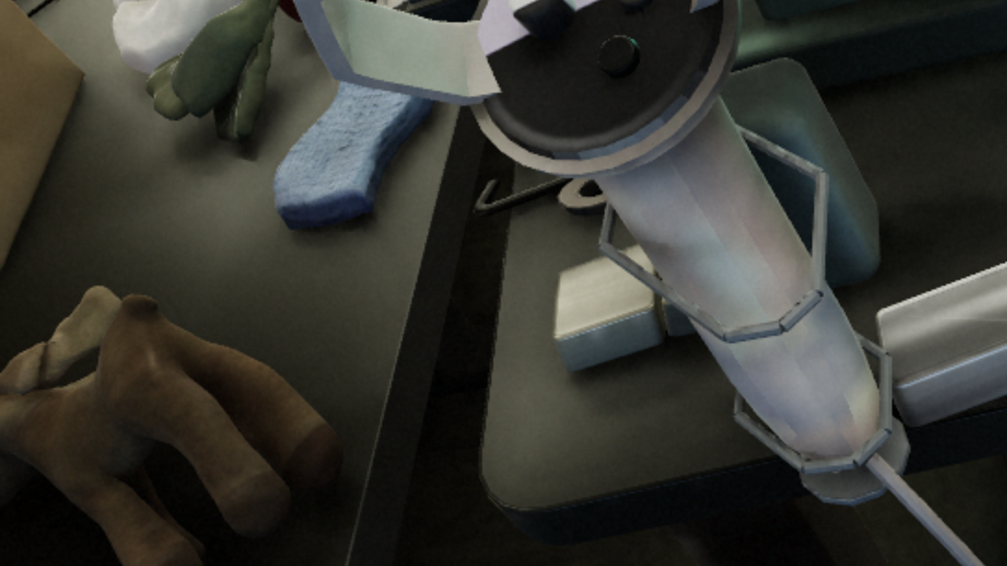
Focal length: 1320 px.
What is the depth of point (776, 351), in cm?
30.0
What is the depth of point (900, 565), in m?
1.272
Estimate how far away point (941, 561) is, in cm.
125.6
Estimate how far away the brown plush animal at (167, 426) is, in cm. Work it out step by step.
True size ~ 9.5 cm
Edge pixels: (99, 524), (224, 346)
Size in the image = sqrt((224 - 99)**2 + (524 - 346)**2) = 218 px
Distance = focal length * true size / size in the image = 1320 * 9.5 / 218 = 57.5 cm
